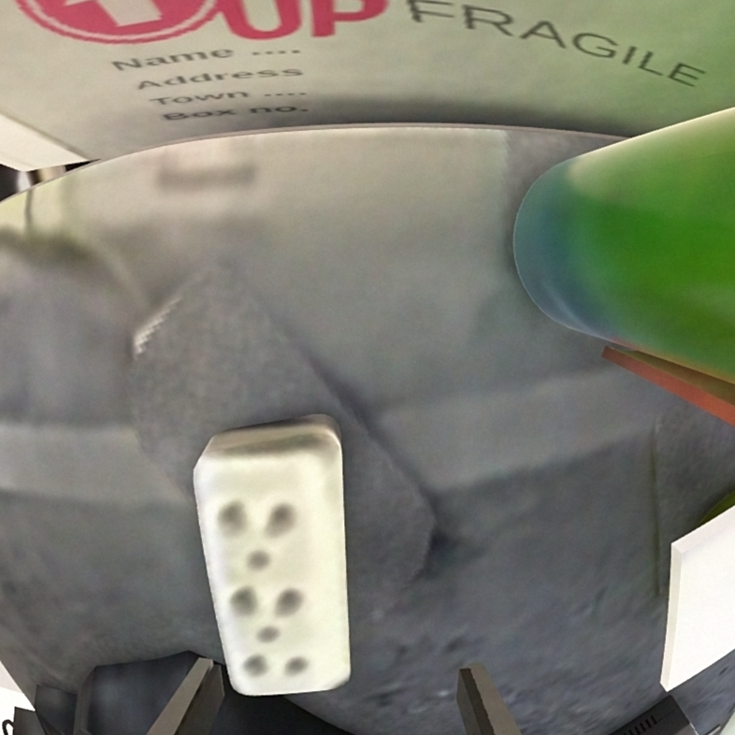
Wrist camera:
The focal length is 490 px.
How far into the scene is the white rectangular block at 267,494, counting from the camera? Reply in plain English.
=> It's about 148 mm away.
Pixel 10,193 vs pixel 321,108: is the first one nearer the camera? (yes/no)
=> no
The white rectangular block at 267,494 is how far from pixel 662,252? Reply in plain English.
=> My estimate is 126 mm.
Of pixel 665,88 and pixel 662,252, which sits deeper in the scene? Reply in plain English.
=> Looks like pixel 665,88.
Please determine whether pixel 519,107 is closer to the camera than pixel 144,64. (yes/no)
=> no
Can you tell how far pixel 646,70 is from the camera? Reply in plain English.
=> Close to 105 mm.
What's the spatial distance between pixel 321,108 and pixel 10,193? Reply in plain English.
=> Just about 557 mm.
